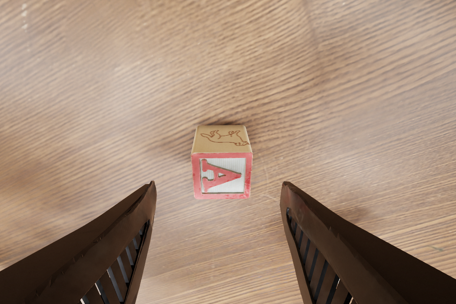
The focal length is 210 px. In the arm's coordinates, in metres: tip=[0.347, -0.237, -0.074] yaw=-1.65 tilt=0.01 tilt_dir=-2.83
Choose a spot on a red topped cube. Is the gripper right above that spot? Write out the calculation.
Red topped cube: at (228, 175)
Spot straight below the gripper: (217, 179)
Error right in the picture ≈ 0.005 m
Error up in the picture ≈ 0.002 m
Picture right, in the arm's axes = (cos(yaw), sin(yaw)) = (cos(-1.65), sin(-1.65)) = (-0.079, -0.997)
Picture up, in the arm's axes = (-sin(yaw), cos(yaw)) = (0.997, -0.079)
Move = error right · picture right + error up · picture up = 0.005 · (-0.079, -0.997) + 0.002 · (0.997, -0.079) = (0.002, -0.005) m
New position = tip + move = (0.347, -0.237) + (0.002, -0.005) = (0.349, -0.242) m
Length of the move = √(0.002² + (-0.005)²) = 0.005 m
Lined up (within 0.02 m)? 0.005 < 0.02, so yes
